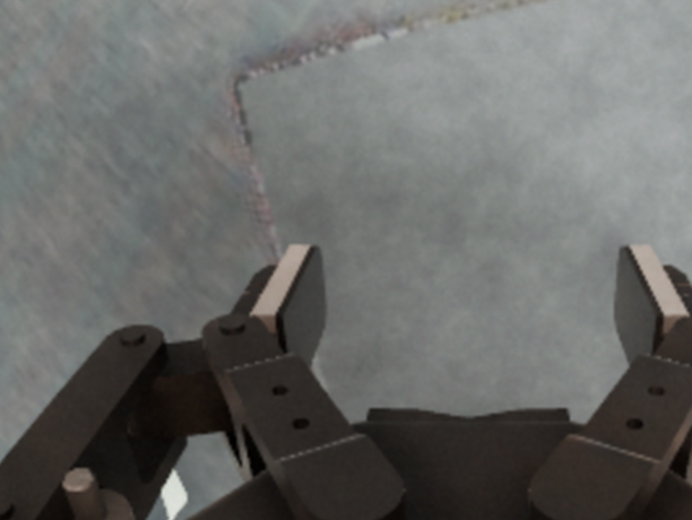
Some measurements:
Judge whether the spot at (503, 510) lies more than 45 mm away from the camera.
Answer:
Yes
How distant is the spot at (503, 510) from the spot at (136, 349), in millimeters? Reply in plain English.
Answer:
That's roughly 72 mm.
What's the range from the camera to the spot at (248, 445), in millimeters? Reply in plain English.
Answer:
It's roughly 115 mm from the lens.
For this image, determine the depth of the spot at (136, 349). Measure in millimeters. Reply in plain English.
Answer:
It's about 130 mm away.
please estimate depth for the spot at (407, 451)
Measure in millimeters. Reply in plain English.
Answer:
About 102 mm.
